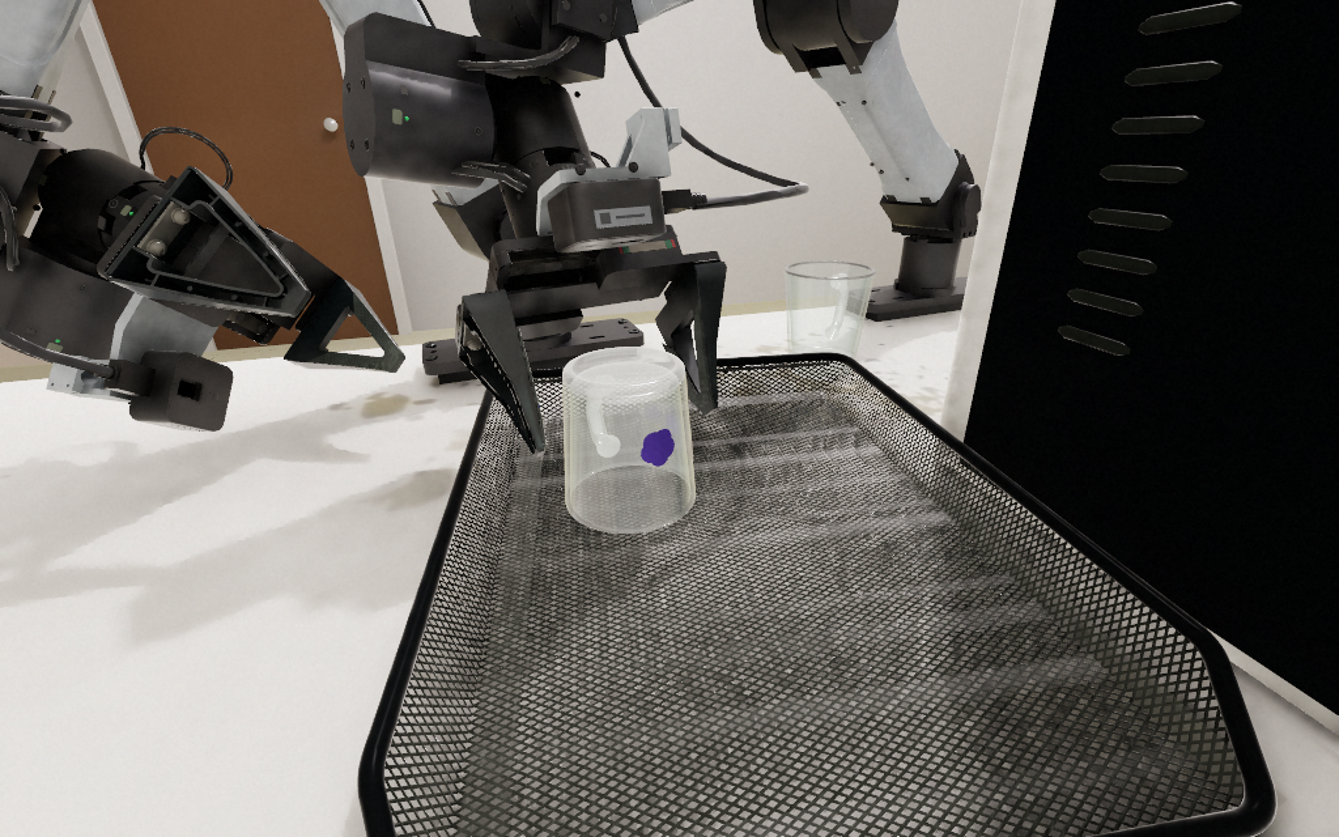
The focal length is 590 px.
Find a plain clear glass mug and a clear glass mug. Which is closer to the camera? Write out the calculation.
Plain clear glass mug: at (815, 305), depth: about 47.4 cm
Clear glass mug: at (629, 406), depth: about 27.8 cm
Depths: 27.8 < 47.4
Closer: clear glass mug
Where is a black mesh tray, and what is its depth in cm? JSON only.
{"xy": [1252, 776], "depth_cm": 17.5}
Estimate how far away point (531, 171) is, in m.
0.321
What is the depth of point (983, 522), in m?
0.293
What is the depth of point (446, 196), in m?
0.464
